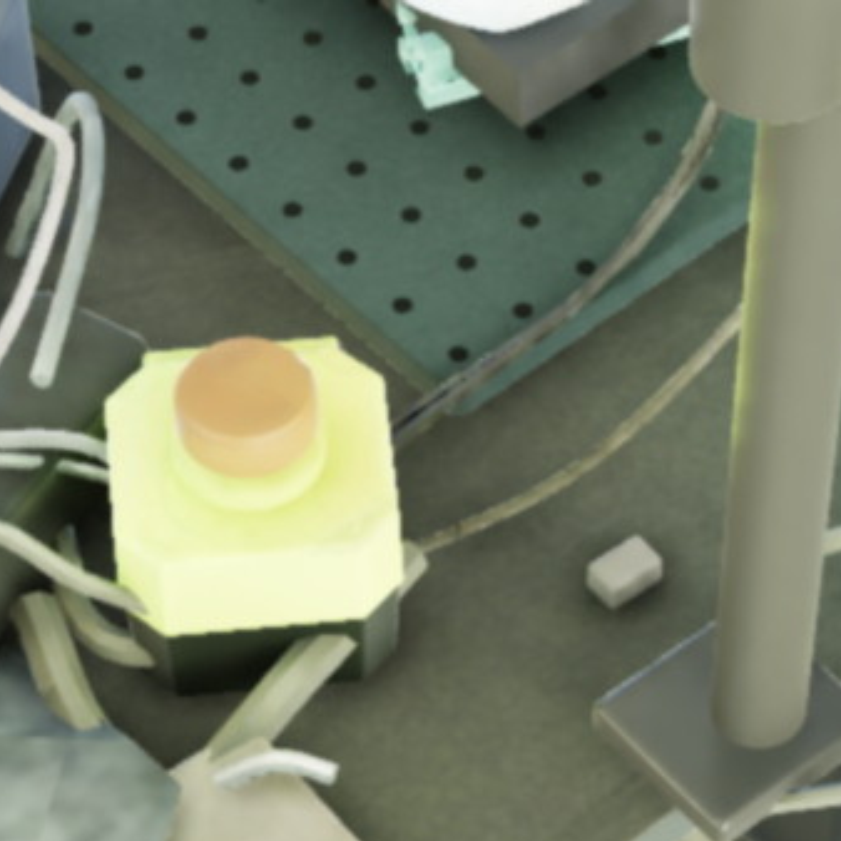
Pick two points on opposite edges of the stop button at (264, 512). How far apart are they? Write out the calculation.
True size ≈ 7.7 cm
Edge pixels: (114, 526), (397, 500)
Size in pixels = √((397 - 114)² + (526 - 500)²) = 284 px
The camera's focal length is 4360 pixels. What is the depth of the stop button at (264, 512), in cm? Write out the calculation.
Depth = focal length · true size / size in pixels = 4360 · 7.7 / 284 = 118.2 cm
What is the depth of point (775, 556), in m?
1.144
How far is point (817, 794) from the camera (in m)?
1.208
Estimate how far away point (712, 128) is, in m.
1.306
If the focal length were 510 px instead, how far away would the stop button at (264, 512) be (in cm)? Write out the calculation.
Depth = focal length · true size / size in pixels = 510 · 7.7 / 284 = 13.8 cm
